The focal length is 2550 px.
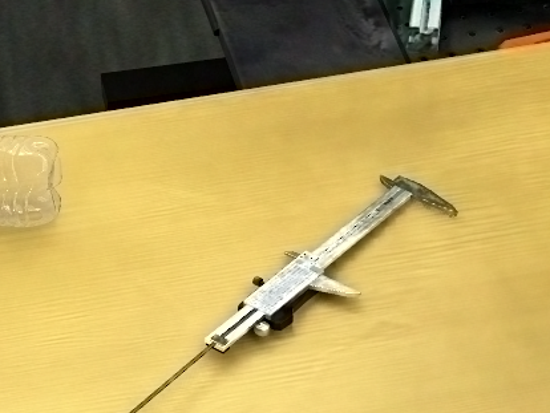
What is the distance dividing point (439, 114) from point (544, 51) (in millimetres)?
119

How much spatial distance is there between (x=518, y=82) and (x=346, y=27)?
0.303 metres

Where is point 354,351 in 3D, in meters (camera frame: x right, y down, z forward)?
(0.054, 0.100, 1.754)

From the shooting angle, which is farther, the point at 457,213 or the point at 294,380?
the point at 457,213

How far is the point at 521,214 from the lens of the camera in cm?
186.5

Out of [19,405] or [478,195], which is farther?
[478,195]

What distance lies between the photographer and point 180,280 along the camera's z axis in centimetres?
181.4

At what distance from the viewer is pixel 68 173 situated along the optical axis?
6.268 feet

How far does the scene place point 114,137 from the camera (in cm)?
194.3

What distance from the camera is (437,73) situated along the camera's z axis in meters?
2.000

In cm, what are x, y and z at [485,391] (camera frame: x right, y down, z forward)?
(14.3, 12.5, 172.1)

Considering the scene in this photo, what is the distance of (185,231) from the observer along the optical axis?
73.08 inches

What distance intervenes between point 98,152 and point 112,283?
15.2 cm

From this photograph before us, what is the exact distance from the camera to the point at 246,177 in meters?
1.904

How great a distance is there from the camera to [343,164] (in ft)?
6.279

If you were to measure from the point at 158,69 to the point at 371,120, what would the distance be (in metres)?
1.462
